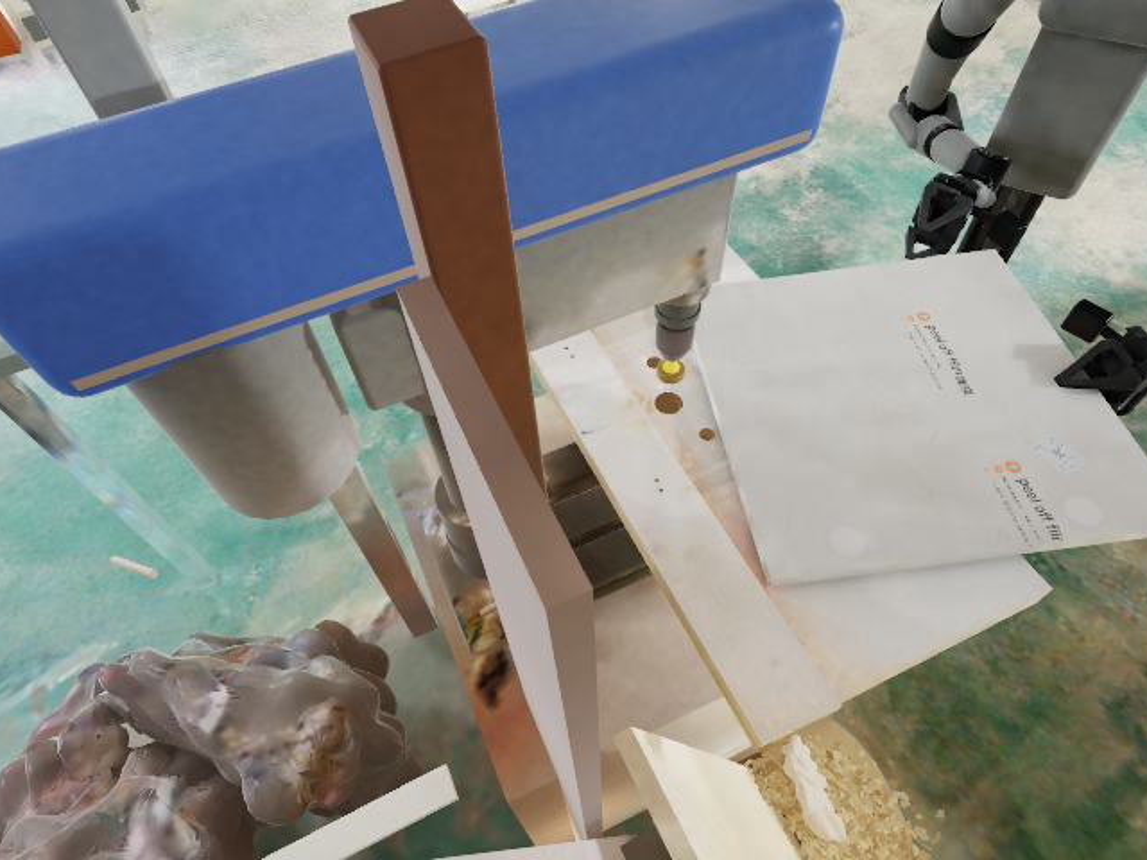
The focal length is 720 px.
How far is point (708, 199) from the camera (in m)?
0.63
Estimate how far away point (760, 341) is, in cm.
94.7
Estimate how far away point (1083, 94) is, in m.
1.16
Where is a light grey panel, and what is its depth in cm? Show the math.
Pixel: (925, 369)
Endpoints: (722, 438), (1098, 389)
Span in the image = √((1098 − 722)² + (438 − 389)²) = 379 px
True span ≈ 45.1 cm
Depth = focal length × true span ÷ span in the image = 720 × 45.1 ÷ 379 = 85.7 cm
